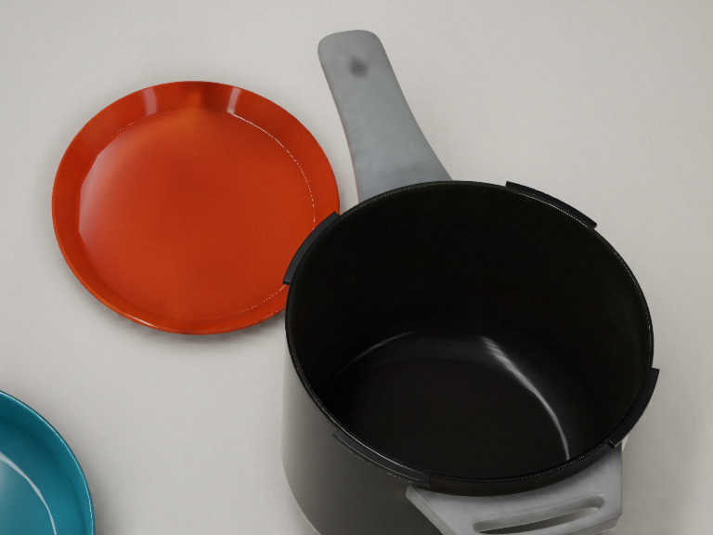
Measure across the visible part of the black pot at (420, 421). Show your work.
Actual size ≈ 11.1 cm
Opposite edges: (283, 281), (640, 287)
Size in the image = √((640 − 283)² + (287 − 281)²) = 357 px
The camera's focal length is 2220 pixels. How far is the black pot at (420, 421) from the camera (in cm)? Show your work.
Depth = focal length × actual size / size in the image = 2220 × 11.1 / 357 = 69.0 cm
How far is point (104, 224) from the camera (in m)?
0.775
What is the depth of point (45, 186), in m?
0.781
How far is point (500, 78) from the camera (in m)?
0.820
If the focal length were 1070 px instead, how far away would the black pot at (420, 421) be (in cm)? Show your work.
Depth = focal length × actual size / size in the image = 1070 × 11.1 / 357 = 33.3 cm
